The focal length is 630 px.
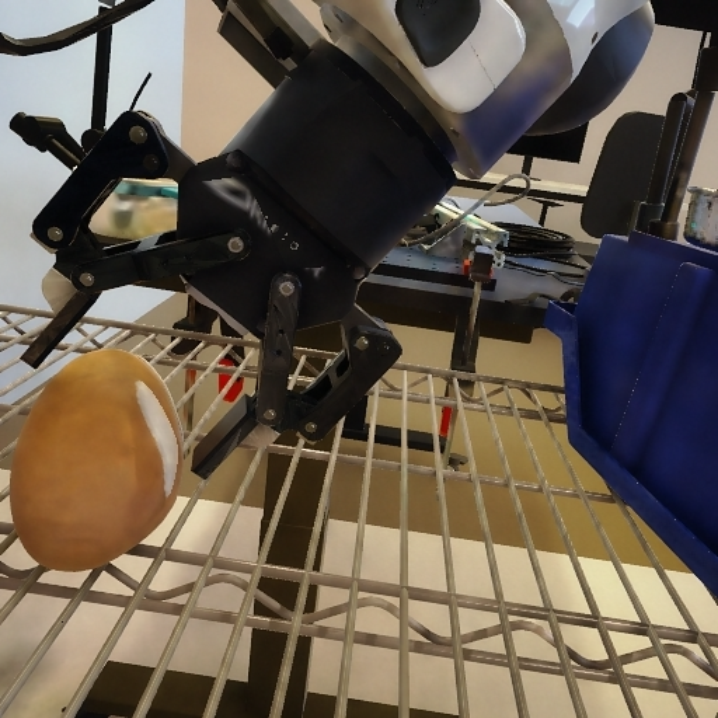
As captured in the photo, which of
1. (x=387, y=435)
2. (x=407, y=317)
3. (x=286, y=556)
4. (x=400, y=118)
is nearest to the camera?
(x=400, y=118)

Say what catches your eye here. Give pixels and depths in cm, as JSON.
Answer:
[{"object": "toy bread", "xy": [93, 432], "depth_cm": 22.6}]

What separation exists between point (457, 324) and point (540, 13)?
1.396 ft

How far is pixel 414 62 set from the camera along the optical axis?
0.186 meters

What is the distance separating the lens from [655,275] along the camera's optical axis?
0.358m

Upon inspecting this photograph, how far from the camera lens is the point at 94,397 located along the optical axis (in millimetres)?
242

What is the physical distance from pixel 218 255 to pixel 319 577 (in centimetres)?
13.4

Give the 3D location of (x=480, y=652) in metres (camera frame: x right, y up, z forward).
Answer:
(0.050, -0.122, 0.263)

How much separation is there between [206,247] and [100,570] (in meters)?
0.130

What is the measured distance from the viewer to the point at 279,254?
24.9 centimetres

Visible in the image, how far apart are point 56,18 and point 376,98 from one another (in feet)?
6.650

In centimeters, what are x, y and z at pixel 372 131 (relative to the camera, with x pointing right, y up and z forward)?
(0.4, 7.7, 21.4)

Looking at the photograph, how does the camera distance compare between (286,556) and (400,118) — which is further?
(286,556)

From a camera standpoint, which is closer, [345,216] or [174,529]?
[345,216]

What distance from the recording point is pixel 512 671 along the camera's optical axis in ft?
0.735

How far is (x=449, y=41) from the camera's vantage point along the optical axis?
0.611 feet

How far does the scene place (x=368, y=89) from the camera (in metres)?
0.211

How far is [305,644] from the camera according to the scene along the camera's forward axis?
85.3 cm
